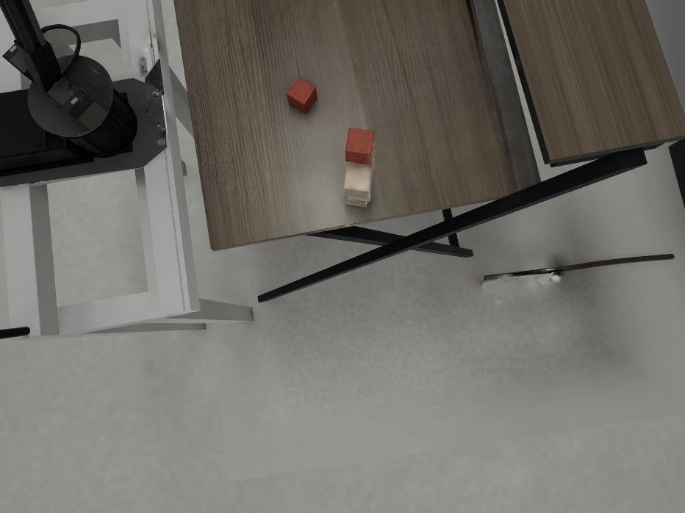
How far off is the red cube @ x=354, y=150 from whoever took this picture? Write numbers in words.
Fifty centimetres.
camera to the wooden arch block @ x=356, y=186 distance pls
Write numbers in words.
Fifty-two centimetres.
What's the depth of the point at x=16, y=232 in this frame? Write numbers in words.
Sixty centimetres.
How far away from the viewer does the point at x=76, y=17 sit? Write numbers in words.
Seventy centimetres.
